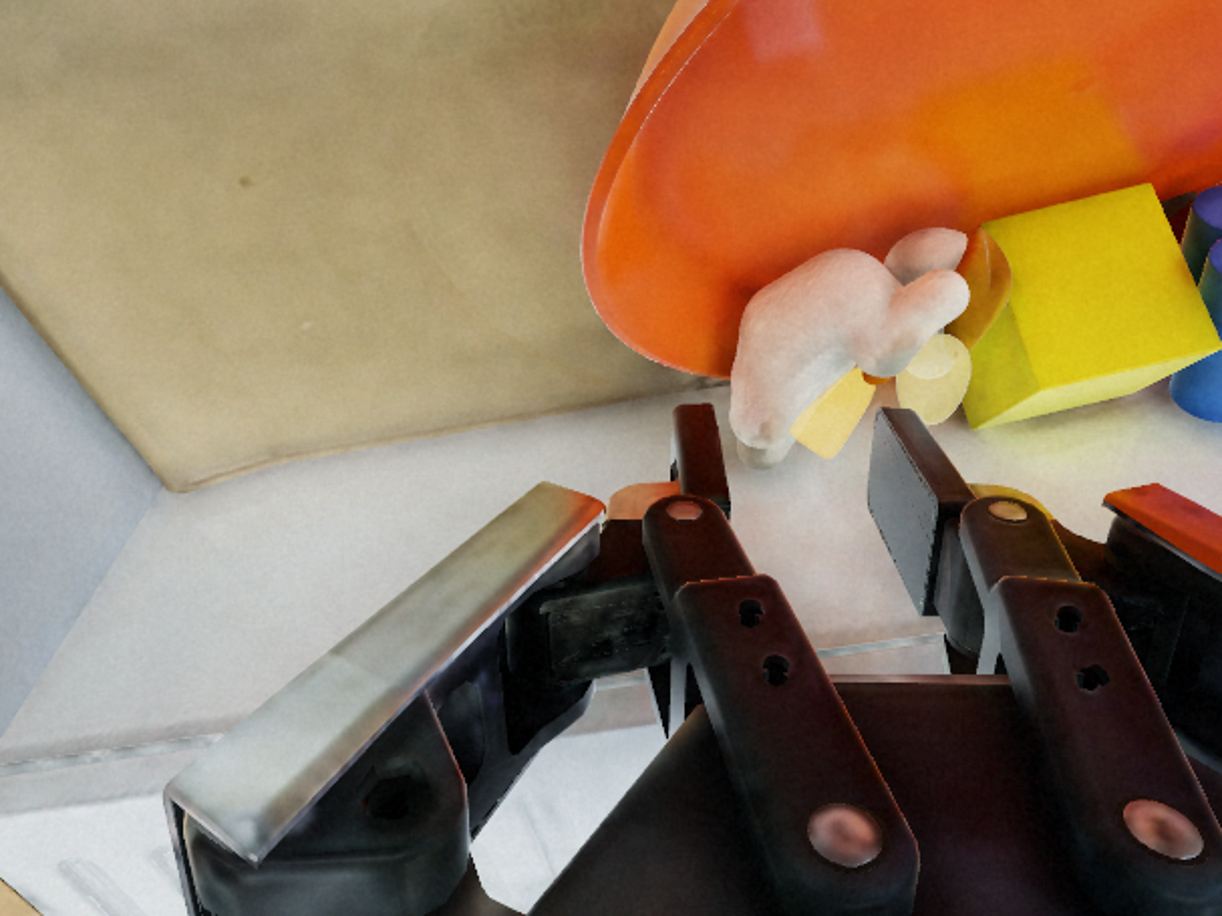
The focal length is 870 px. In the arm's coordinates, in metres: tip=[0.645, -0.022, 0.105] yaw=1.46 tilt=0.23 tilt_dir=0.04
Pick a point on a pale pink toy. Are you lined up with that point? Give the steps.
Pale pink toy: at (876, 329)
Spot straight below the gripper: (777, 403)
Offset right in the image: about 0.018 m
Offset up in the image: about 0.018 m
Image right, in the arm's axes = (cos(yaw), sin(yaw)) = (cos(1.46), sin(1.46)) = (0.111, 0.994)
Image up, in the arm's axes = (-sin(yaw), cos(yaw)) = (-0.994, 0.111)
Move = offset right * image right + offset up * image up = 0.018 * (0.111, 0.994) + 0.018 * (-0.994, 0.111) = (-0.016, 0.020) m
Target = tip + move = (0.645, -0.022) + (-0.016, 0.020) = (0.629, -0.002) m
Length of the move = sqrt((-0.016)^2 + 0.020^2) = 0.026 m
Lined up (within 0.02 m)? 0.026 >= 0.02, so no
